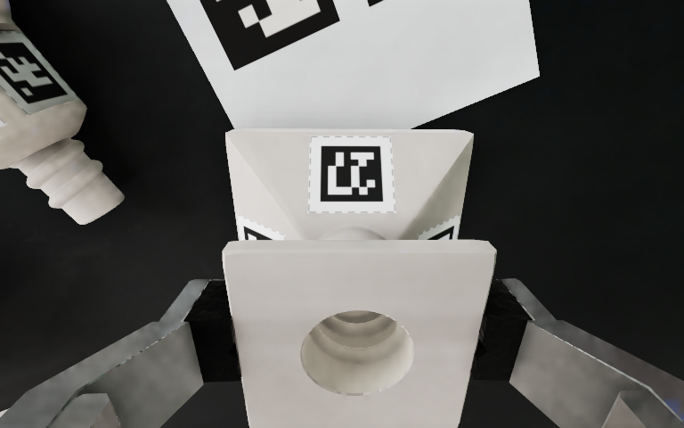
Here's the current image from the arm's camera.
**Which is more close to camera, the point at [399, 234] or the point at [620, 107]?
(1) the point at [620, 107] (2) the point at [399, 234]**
(2)

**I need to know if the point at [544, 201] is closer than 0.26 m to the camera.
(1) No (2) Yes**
(2)

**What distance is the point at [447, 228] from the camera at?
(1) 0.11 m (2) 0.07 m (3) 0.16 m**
(1)

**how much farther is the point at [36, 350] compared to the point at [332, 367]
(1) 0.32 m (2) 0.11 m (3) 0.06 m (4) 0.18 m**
(2)

